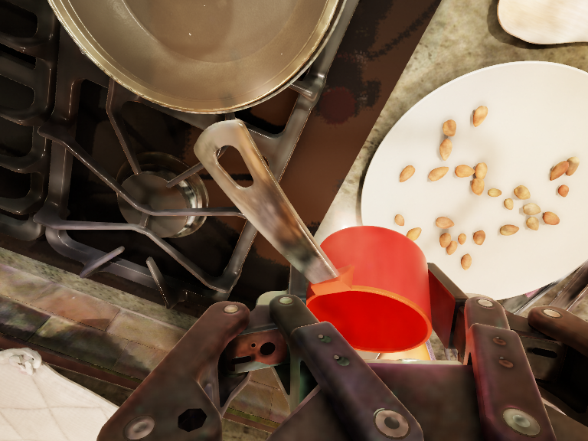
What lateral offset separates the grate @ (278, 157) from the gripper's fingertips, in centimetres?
4.9 centimetres left.
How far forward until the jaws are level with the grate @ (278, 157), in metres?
The grate @ (278, 157) is 0.185 metres ahead.
